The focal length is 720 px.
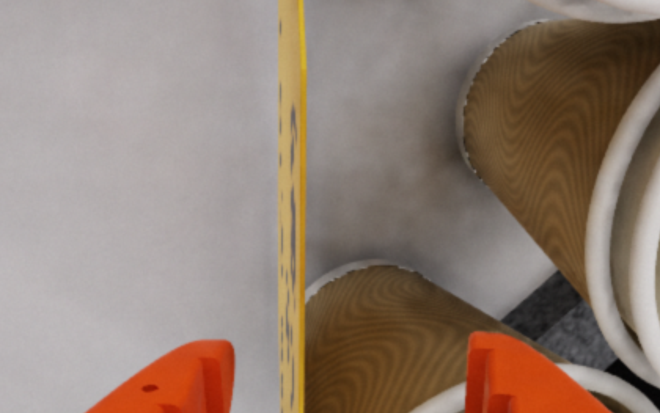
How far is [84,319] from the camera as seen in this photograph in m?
0.196

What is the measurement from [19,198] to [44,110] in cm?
2.3

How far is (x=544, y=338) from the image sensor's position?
0.220 metres

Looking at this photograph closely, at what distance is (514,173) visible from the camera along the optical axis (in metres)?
0.164

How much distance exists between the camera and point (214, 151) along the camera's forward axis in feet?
0.627

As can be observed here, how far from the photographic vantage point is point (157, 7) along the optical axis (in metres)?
0.175

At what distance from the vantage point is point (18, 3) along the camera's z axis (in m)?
0.167

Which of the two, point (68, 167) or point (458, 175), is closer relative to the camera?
point (68, 167)

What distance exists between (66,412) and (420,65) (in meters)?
0.138

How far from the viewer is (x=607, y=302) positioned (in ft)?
0.420

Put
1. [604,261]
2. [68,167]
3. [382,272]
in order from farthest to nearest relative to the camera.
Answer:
[382,272] > [68,167] > [604,261]

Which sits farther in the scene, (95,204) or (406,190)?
(406,190)

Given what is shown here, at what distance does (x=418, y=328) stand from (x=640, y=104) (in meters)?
0.069

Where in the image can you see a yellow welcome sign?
[300,107]

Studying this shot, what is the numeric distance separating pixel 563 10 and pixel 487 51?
0.305ft

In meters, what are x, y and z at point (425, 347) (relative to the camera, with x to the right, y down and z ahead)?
(0.020, 0.029, 0.150)

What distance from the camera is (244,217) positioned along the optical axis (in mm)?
200

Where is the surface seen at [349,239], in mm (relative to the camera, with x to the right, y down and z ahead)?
(6, 10, 211)
